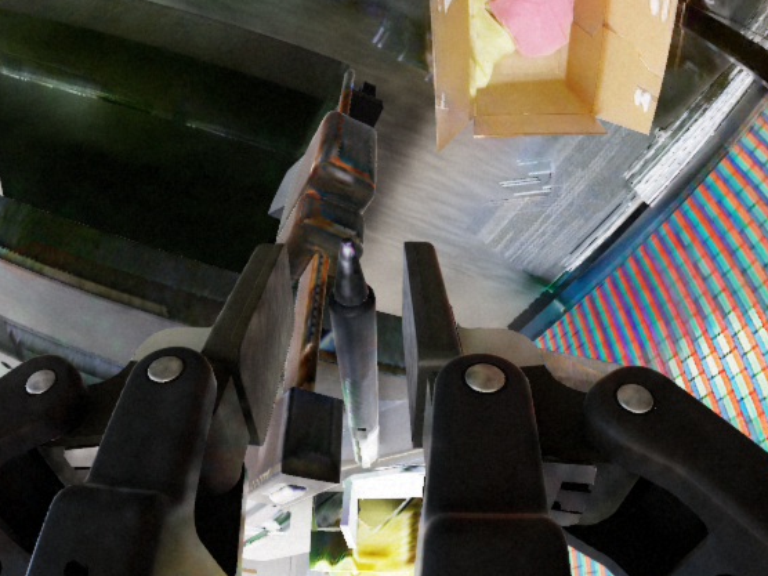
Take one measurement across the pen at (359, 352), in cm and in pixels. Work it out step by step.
Real span ≈ 1.0 cm
Endpoints: (337, 353), (377, 352)
Span in pixels = √((377 − 337)² + (353 − 352)²) = 40 px
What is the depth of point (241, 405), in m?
0.061
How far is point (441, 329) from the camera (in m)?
0.062
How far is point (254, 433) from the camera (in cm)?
6.4
